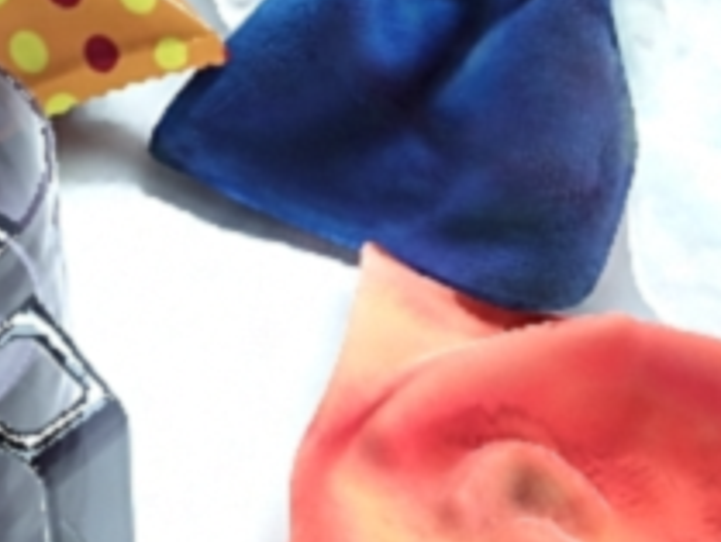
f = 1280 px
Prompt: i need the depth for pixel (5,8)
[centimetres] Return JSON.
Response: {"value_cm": 34.9}

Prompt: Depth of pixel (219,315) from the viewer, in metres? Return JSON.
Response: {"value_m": 0.336}

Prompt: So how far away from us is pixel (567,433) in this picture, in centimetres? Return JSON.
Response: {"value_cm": 29.9}

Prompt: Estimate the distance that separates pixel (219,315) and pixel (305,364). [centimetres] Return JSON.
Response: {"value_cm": 2.7}

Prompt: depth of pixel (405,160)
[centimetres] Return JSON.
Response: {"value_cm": 36.2}

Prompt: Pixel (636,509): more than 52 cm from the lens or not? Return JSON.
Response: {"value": false}

